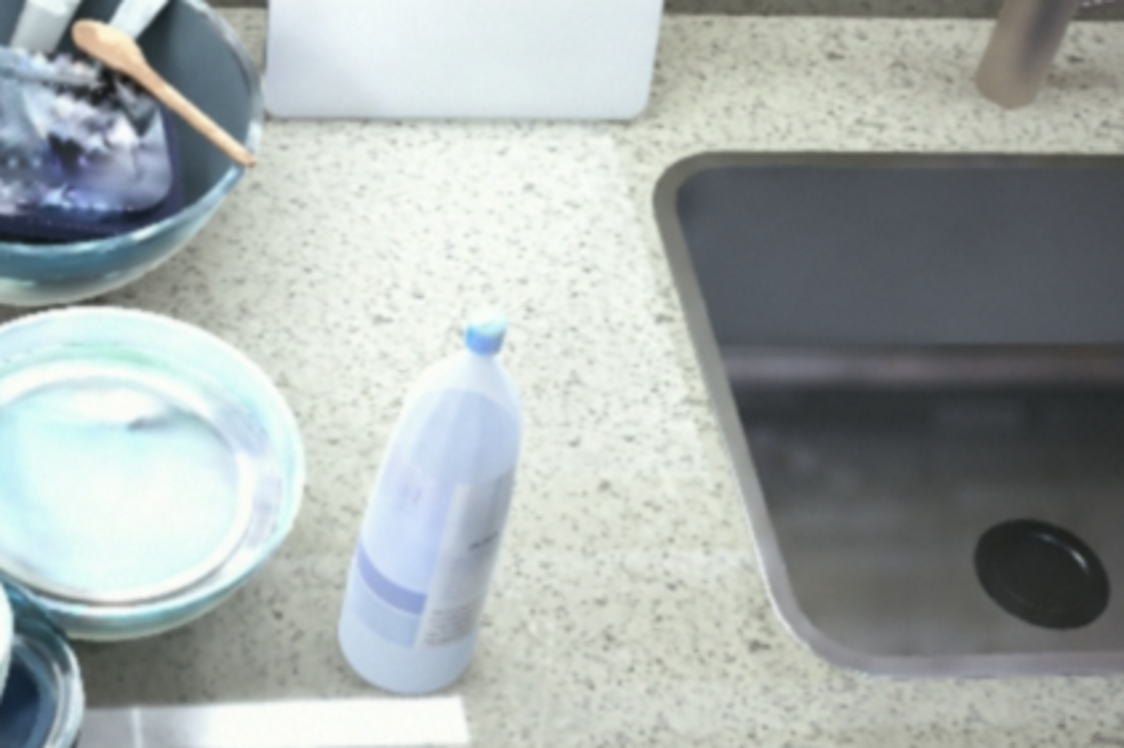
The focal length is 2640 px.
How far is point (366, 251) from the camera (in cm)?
158.5
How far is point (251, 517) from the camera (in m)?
1.359
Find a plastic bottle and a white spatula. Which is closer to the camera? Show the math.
Plastic bottle: pixel (430, 586), depth ≈ 129.5 cm
White spatula: pixel (137, 14), depth ≈ 155.5 cm
Depths: 129.5 < 155.5
Answer: plastic bottle
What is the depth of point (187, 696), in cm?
134.7
